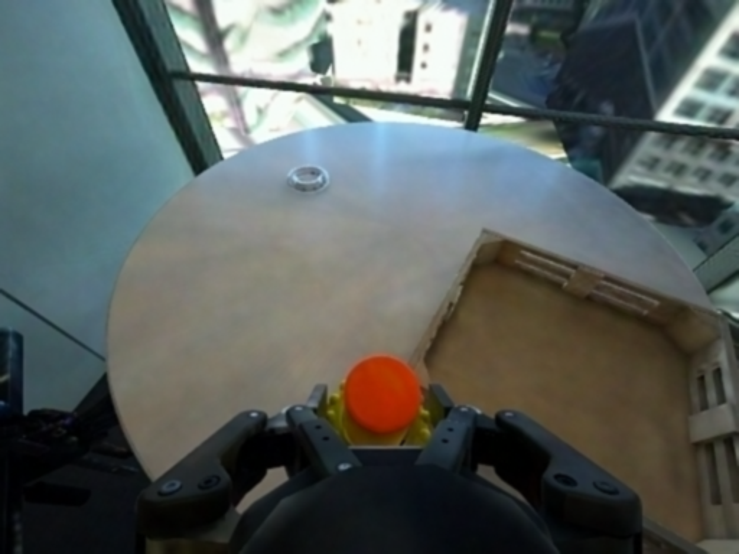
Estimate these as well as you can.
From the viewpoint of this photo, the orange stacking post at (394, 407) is fifteen centimetres away.
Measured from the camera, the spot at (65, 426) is forty centimetres away.
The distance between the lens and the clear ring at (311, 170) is sixty-two centimetres.
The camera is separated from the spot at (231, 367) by thirty-six centimetres.
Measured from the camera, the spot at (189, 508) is eight centimetres away.
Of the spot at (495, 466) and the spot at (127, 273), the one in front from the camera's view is the spot at (495, 466).
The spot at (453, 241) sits fifty-one centimetres from the camera.
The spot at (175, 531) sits eight centimetres from the camera.
